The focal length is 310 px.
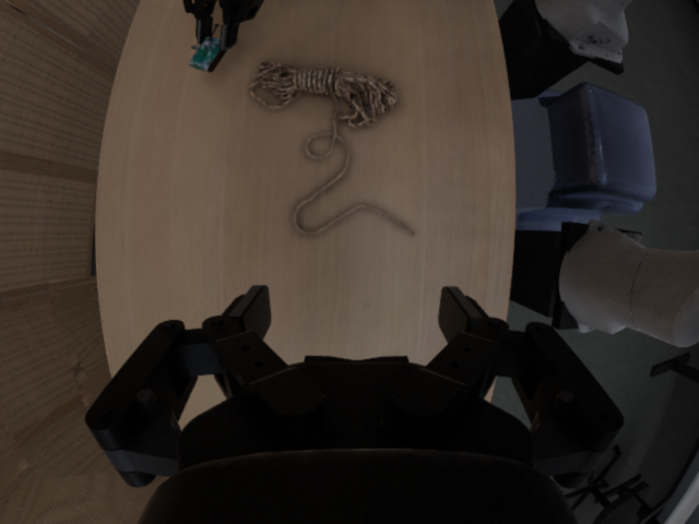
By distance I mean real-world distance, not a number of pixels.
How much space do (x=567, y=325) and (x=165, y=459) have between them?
52.5 centimetres

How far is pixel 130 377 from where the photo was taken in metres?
0.067

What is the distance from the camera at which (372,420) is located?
0.204ft

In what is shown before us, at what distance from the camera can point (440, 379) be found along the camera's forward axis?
6.3 cm

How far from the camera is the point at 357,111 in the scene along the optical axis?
0.379 meters

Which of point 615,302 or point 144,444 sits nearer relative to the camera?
point 144,444

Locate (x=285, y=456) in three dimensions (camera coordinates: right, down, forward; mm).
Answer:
(-7, 20, 27)

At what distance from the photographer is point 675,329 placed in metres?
0.185

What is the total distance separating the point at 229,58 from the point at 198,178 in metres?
0.200

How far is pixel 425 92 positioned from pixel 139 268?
51.5cm

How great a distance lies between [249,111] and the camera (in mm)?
388

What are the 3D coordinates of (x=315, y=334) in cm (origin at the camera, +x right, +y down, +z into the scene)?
(-4.8, 10.2, 42.0)

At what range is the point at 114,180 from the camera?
1.305 ft

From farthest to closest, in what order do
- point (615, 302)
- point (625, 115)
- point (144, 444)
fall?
point (625, 115)
point (615, 302)
point (144, 444)

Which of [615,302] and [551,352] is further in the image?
[615,302]

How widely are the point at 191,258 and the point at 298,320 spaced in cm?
18.4

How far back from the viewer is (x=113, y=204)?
0.402 m
